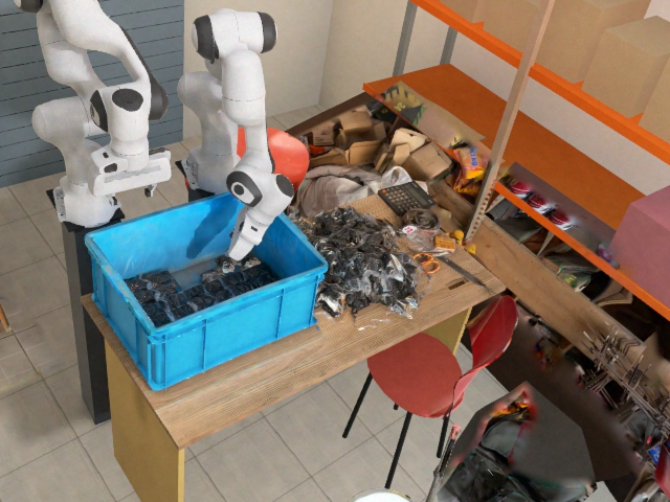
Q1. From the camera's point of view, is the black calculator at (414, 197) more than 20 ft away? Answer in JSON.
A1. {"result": false}

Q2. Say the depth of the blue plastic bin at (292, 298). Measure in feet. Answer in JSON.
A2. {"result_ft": 7.1}

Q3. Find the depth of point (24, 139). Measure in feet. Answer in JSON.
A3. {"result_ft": 12.0}

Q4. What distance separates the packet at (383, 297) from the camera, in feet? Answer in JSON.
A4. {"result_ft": 7.9}

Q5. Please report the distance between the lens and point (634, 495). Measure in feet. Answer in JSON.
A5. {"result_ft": 8.5}

